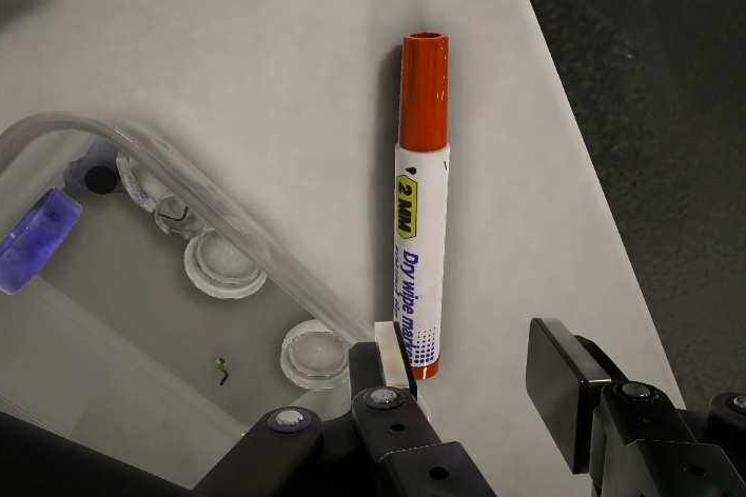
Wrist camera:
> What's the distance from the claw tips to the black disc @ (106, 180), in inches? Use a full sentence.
The straight-line distance between the gripper tips and the black disc @ (106, 180) is 5.4 inches.
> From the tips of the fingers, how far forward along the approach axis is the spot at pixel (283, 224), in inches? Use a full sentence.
Looking down the gripper's axis, the fingertips are behind the spot at pixel (283, 224) by 3.3 inches.
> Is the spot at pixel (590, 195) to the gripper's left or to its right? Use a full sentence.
With respect to the fingers, the spot at pixel (590, 195) is located on the right.
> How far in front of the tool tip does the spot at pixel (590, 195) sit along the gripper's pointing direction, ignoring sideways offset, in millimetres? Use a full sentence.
In the pointing direction, the distance still to close between the jaws and the spot at pixel (590, 195) is 83 millimetres.
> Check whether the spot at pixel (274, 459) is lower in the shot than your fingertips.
Yes.
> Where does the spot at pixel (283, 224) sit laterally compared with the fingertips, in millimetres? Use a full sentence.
To line the gripper up with the spot at pixel (283, 224), it needs to move 54 millimetres to the left.
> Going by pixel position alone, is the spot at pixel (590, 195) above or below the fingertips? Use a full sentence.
The spot at pixel (590, 195) appears above the fingertips in the picture.
